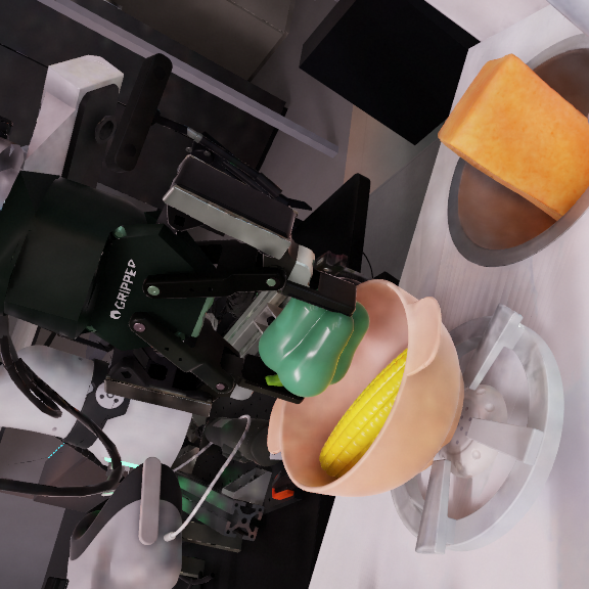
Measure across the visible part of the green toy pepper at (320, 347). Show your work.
Actual span ~ 4.8 cm
Opposite edges: (271, 323), (351, 362)
Span in pixels = sqrt((351 - 271)**2 + (362 - 323)**2) = 89 px
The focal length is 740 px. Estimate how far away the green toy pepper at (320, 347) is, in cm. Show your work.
Distance from the camera = focal length * actual span / span in pixels = 740 * 4.8 / 89 = 39.9 cm
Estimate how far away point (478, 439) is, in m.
0.377
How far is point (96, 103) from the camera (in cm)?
38.9
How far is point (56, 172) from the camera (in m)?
0.398
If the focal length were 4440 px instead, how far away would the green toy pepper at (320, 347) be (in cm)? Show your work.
Distance from the camera = focal length * actual span / span in pixels = 4440 * 4.8 / 89 = 239.5 cm
